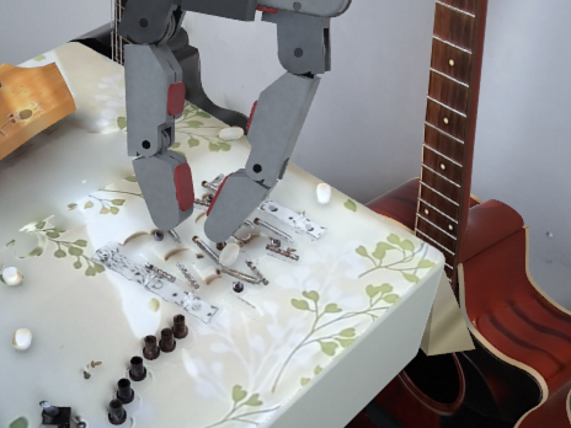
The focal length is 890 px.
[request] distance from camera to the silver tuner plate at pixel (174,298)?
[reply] 60.4cm or so.
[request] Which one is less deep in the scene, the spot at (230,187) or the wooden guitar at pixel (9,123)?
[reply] It looks like the spot at (230,187) is nearer.
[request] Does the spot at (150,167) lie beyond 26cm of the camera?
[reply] Yes
